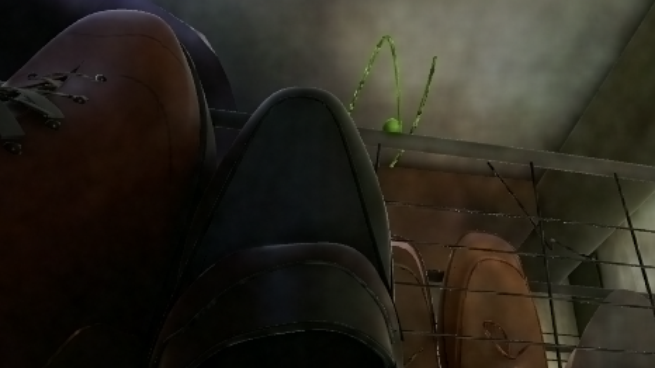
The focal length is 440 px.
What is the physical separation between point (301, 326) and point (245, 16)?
0.490 metres

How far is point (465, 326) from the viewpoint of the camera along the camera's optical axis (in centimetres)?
37.5

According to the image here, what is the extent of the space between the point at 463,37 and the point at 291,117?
1.136 ft

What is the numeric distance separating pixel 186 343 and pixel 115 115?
0.110 metres

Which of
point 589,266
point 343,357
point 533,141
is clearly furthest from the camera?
point 589,266

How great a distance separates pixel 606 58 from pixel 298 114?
1.482 ft

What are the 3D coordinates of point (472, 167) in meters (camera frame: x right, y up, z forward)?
(0.243, 0.027, 0.693)

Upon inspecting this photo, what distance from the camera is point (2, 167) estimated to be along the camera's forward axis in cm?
14.3

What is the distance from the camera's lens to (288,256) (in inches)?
6.04

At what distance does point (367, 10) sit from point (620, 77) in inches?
12.07

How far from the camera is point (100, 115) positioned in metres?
0.201

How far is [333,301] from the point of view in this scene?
0.131 m

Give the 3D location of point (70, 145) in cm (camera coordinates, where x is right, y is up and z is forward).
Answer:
(-8.9, 1.3, 17.4)

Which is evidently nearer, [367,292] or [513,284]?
[367,292]

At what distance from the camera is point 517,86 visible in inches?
21.72

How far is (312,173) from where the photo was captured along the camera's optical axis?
0.229m

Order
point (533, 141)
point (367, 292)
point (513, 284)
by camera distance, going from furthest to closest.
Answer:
point (533, 141), point (513, 284), point (367, 292)

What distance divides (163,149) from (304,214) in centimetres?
7.1

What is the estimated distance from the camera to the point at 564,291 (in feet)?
1.484

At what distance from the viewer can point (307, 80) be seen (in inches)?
23.69

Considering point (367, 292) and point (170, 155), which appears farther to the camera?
point (170, 155)

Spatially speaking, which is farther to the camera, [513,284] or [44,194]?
[513,284]

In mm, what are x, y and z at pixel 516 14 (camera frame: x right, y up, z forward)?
(218, 194, 475)
